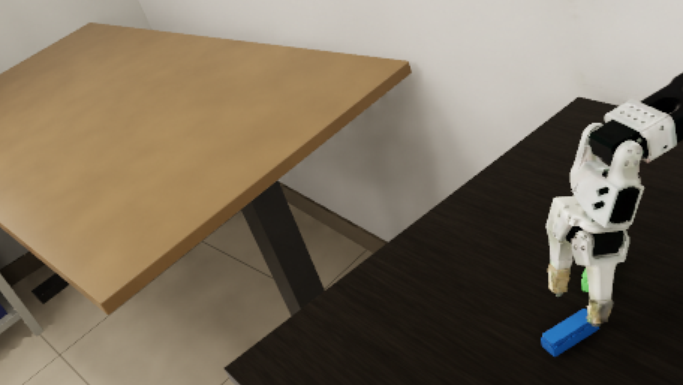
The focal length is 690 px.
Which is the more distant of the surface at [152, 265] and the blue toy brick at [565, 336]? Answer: surface at [152, 265]
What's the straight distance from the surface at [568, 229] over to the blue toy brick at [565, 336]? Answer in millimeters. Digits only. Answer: 115
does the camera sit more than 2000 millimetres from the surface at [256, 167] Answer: No.
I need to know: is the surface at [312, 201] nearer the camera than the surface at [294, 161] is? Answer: No.
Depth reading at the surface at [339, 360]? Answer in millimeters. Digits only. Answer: 781
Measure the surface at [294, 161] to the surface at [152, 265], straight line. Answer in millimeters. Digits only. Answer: 318
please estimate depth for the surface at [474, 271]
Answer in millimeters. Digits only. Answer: 834
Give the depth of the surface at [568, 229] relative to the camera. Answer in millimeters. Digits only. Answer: 660
